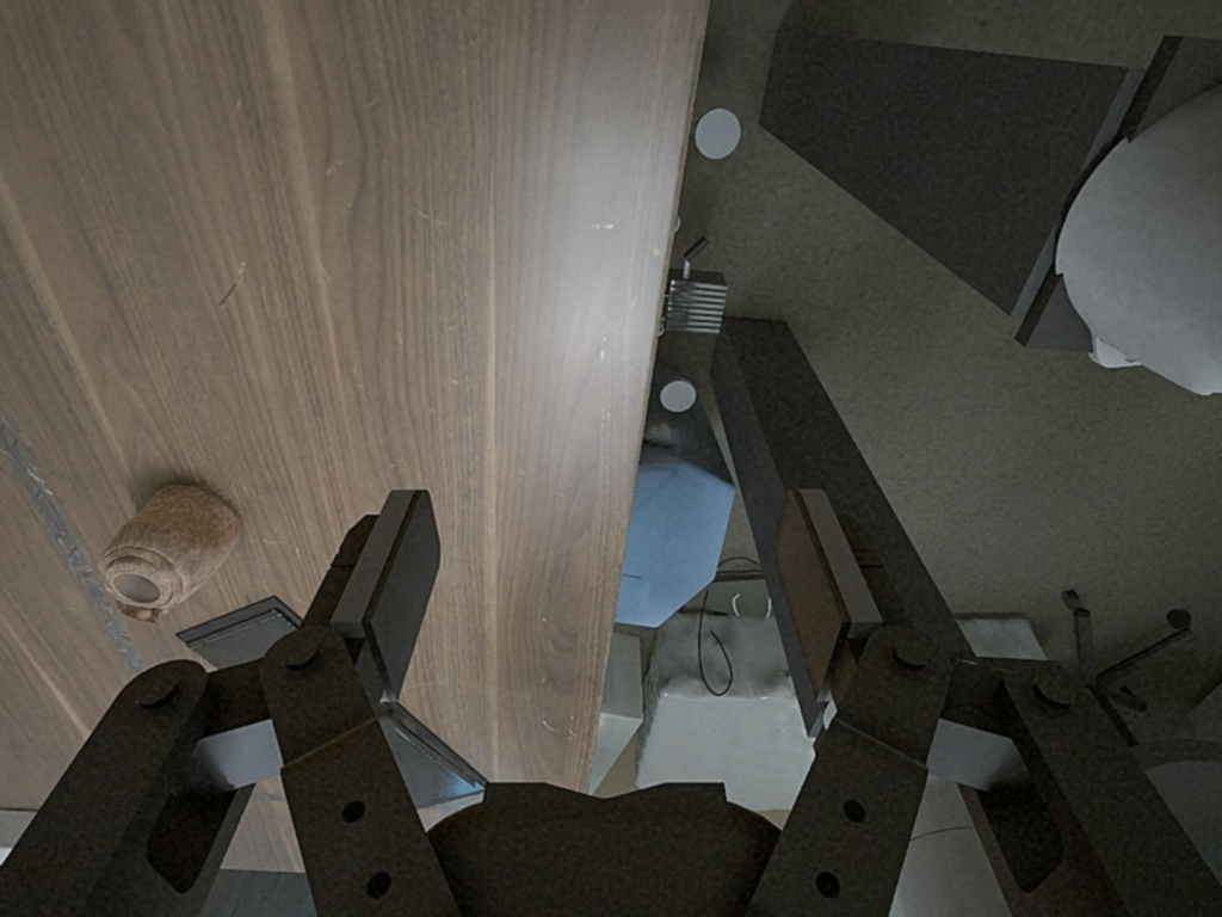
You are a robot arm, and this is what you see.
<question>I'm curious how wide the brown wrap roll located at x=142, y=586 is. (Unit: centimeters) Just the number.</question>
<answer>6.7</answer>
